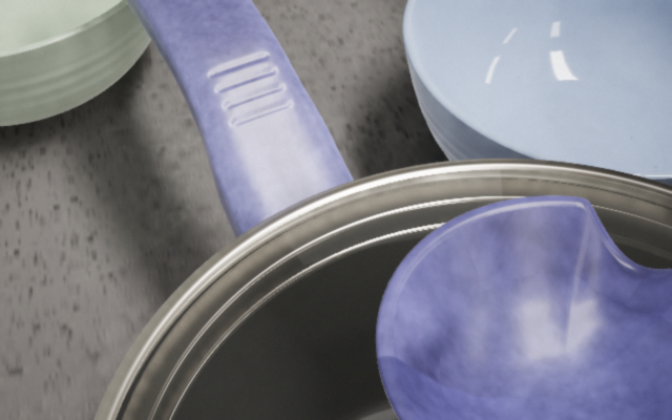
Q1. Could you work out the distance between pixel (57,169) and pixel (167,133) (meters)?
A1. 0.042 m

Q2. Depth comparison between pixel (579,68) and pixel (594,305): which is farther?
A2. pixel (579,68)

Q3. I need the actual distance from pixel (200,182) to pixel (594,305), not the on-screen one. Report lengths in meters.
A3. 0.215 m

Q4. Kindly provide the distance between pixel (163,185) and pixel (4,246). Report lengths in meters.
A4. 0.057 m

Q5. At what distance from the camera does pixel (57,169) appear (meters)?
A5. 0.375 m

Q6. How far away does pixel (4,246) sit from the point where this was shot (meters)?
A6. 0.350 m

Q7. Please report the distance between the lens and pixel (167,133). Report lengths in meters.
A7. 0.386 m

